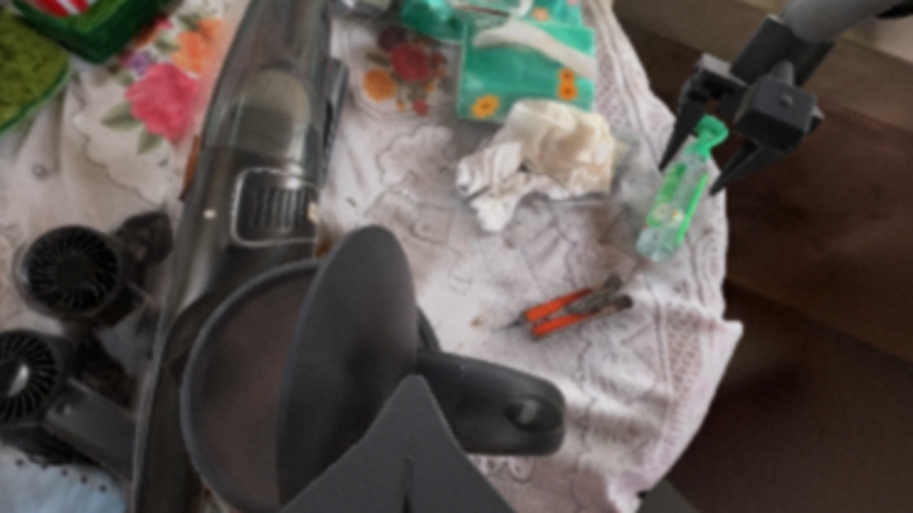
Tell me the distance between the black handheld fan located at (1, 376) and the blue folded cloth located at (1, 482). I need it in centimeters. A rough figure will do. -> 9 cm
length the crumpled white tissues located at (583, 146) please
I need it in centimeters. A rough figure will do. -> 13 cm
